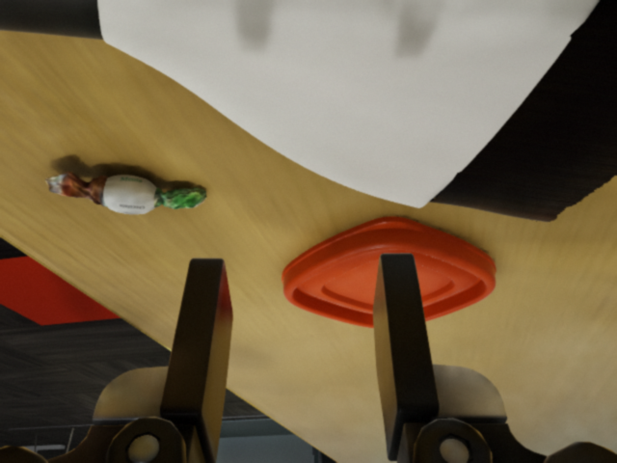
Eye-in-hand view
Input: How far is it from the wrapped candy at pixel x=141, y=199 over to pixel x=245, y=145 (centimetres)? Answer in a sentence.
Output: distance from the wrapped candy at pixel x=141, y=199 to pixel x=245, y=145 is roughly 5.4 centimeters
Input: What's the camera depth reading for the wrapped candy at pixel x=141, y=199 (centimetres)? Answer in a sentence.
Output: The distance from the camera to the wrapped candy at pixel x=141, y=199 is 24.7 centimeters.
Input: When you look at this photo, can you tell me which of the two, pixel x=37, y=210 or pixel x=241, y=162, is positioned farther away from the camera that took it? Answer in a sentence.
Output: In this photo, of pixel x=37, y=210 and pixel x=241, y=162, the more distant one is pixel x=37, y=210.
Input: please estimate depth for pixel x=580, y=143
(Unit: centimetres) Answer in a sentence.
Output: From the lens, pixel x=580, y=143 is about 18.8 centimeters away.
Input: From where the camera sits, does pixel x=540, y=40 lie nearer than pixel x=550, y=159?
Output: Yes.
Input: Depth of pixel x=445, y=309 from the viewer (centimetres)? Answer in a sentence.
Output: Pixel x=445, y=309 lies at roughly 36.0 centimeters from the camera.
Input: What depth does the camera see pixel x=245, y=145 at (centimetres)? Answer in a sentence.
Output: The camera depth at pixel x=245, y=145 is 23.4 centimeters.
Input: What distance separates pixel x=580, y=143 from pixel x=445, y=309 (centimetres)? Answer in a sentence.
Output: The real-world distance between pixel x=580, y=143 and pixel x=445, y=309 is approximately 19.0 centimeters.
